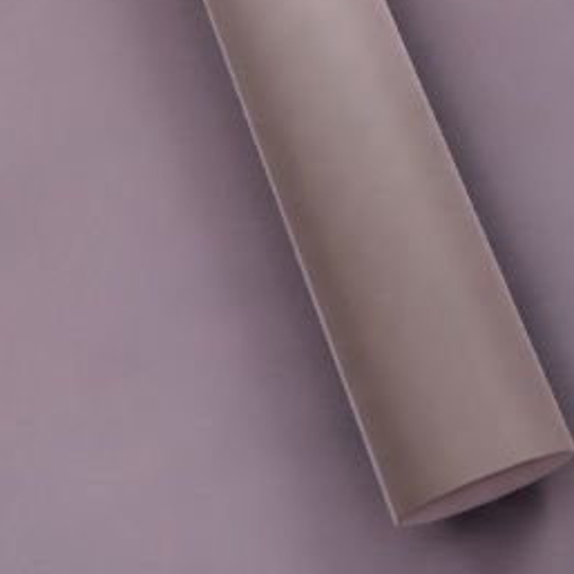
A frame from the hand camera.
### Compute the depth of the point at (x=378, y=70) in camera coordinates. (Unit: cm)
Approximately 18.5 centimeters

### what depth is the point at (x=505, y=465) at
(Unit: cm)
Approximately 16.7 centimeters

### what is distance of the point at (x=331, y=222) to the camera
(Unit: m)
Approximately 0.180 meters

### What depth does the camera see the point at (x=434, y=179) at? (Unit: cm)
Approximately 18.1 centimeters

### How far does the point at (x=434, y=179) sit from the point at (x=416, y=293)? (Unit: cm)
Approximately 1.7 centimeters

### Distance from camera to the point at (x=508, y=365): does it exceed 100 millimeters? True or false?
True

